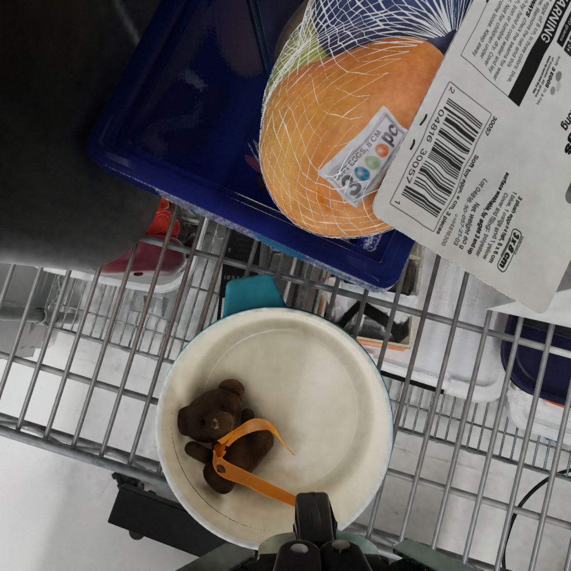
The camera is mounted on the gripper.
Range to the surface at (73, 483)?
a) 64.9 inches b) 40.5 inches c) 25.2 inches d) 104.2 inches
b) 40.5 inches
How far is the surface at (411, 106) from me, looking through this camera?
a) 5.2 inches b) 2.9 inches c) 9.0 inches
a) 5.2 inches
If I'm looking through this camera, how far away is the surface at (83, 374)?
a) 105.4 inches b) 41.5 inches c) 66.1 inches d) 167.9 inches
b) 41.5 inches
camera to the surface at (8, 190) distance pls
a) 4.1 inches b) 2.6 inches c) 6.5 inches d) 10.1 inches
c) 6.5 inches
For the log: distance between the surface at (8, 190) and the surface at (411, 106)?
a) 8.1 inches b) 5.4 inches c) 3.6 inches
b) 5.4 inches
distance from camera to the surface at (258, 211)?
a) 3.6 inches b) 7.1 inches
b) 7.1 inches
